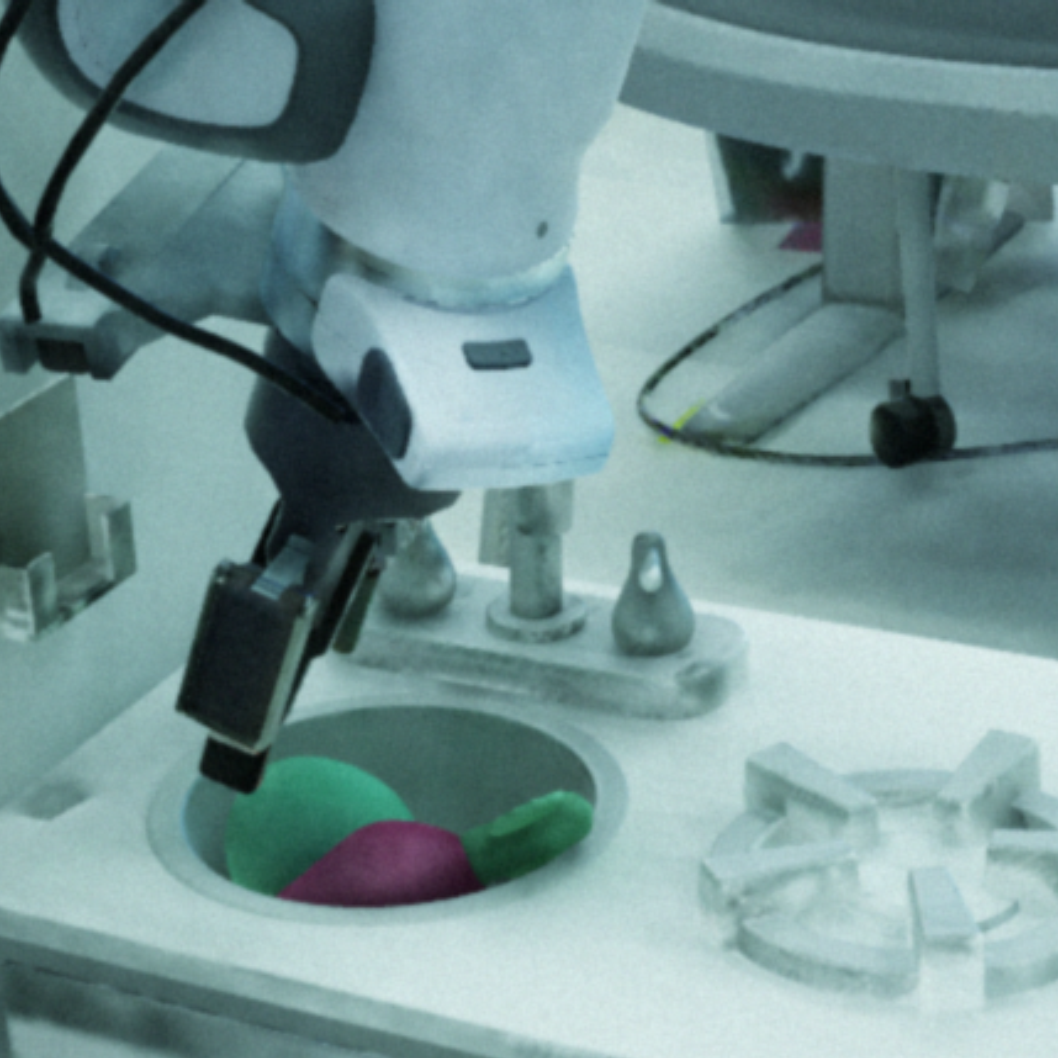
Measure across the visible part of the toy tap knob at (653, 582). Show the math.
Actual size: about 4.4 cm
Endpoints: (653, 530), (653, 655)
Size in pixels = 655 - 530 = 125 px
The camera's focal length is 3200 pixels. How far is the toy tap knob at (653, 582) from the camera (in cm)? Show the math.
Depth = focal length * actual size / size in pixels = 3200 * 4.4 / 125 = 112.6 cm
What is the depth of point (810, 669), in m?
1.16
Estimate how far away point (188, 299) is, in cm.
96.2
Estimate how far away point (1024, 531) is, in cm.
233.0
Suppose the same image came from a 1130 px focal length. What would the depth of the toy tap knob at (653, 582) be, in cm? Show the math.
Depth = focal length * actual size / size in pixels = 1130 * 4.4 / 125 = 39.8 cm
